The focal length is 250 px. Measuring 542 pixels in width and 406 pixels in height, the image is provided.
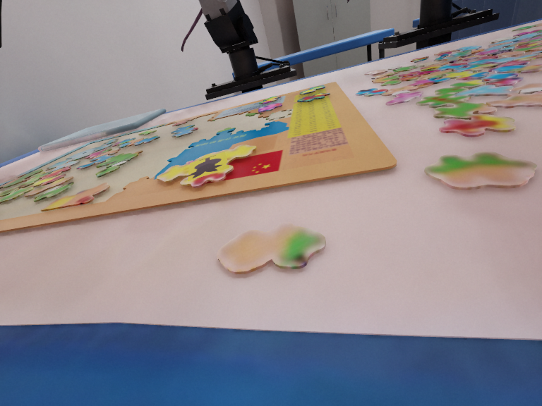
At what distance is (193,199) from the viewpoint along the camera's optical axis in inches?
5.51

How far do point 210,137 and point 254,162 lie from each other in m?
0.12

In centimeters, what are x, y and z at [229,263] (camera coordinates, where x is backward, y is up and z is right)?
(-8.9, -2.2, -1.5)

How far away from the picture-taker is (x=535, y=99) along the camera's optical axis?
14.5 cm

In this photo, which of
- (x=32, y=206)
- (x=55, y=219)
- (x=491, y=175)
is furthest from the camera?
(x=32, y=206)

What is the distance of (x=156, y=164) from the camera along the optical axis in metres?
0.22

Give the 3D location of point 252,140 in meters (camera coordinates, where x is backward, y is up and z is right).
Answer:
(-0.210, 0.053, -0.016)

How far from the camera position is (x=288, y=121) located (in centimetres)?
23.4

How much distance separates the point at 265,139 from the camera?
0.20 metres

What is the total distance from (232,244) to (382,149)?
9.6 cm

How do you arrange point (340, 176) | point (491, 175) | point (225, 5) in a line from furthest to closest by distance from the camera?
point (225, 5) → point (340, 176) → point (491, 175)

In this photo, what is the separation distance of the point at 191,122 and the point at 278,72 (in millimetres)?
320

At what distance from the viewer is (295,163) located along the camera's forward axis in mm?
148

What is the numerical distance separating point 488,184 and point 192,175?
151 millimetres

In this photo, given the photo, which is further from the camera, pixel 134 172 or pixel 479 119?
pixel 134 172

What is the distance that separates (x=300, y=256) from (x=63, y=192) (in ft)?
0.79

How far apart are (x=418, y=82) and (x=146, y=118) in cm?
49.0

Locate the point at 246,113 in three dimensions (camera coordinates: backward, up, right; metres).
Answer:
(-0.330, 0.119, -0.032)

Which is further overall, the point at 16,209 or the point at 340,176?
the point at 16,209

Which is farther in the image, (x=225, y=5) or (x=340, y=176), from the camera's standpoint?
(x=225, y=5)

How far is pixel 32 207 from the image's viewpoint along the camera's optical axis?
0.672ft

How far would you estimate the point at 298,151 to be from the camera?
16.2cm

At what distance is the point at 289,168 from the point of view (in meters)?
0.14
